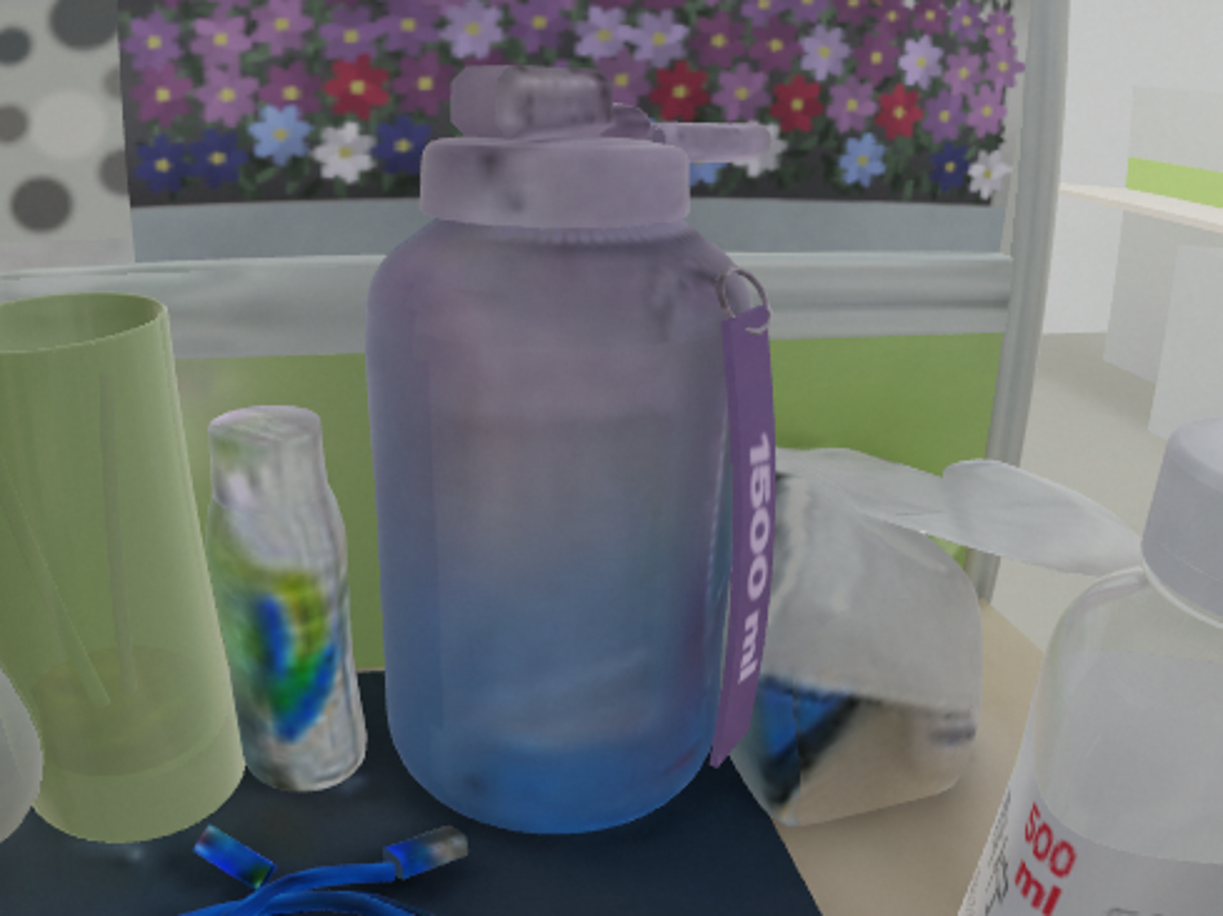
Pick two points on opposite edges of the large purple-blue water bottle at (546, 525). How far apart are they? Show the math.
True size ~ 11.1 cm
Edge pixels: (378, 525), (774, 525)
Size in pixels = 774 - 378 = 396 px
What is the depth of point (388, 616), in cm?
27.4
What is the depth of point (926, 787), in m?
0.283
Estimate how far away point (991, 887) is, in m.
0.132
